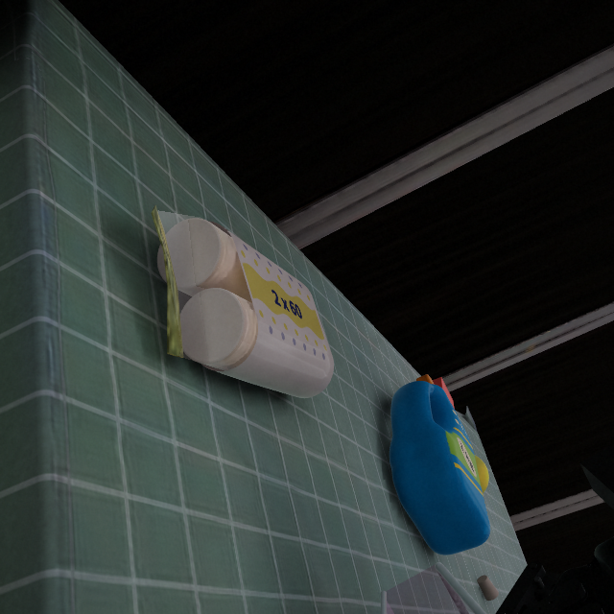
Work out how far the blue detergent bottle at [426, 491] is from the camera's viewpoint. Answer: Close to 718 mm.
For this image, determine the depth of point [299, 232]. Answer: Looks like 1044 mm.
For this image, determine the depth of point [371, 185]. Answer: Depth: 1001 mm.
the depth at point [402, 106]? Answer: Maybe 938 mm.
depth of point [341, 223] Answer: The camera is 1041 mm from point [341, 223].
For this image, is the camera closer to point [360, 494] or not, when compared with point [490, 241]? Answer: Yes.
